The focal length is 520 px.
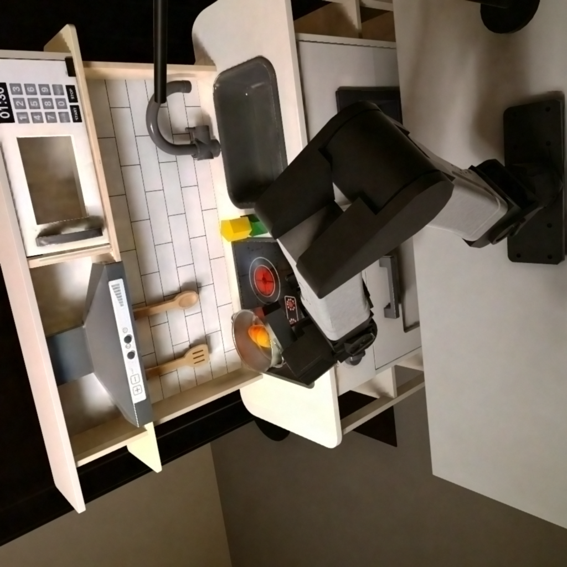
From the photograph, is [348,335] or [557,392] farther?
[557,392]

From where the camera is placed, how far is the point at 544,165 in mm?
624

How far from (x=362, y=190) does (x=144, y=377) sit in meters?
0.601

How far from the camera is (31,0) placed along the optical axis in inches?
56.77

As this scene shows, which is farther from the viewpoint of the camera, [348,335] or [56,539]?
[56,539]

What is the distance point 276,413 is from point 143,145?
0.574 metres

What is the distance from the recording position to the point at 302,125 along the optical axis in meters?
0.808

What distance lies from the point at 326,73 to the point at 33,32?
1.068 meters

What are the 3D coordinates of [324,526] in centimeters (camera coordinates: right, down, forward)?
(15.6, 93.4, 198.2)

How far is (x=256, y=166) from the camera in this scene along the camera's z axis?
3.268 feet

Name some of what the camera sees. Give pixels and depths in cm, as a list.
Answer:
- wooden spoon (184, 300): 97.9 cm
- tap spout (155, 131): 88.5 cm
- yellow block (230, 231): 87.9 cm
- wooden slotted spatula (188, 356): 99.1 cm

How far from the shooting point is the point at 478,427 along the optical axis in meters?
0.820

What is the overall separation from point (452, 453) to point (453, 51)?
2.060 feet

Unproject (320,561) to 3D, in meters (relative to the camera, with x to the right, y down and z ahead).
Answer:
(0.147, 1.107, 2.058)

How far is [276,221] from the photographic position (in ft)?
1.296

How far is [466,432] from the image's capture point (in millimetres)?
839

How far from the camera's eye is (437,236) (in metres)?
0.796

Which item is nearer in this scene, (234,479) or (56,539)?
(56,539)
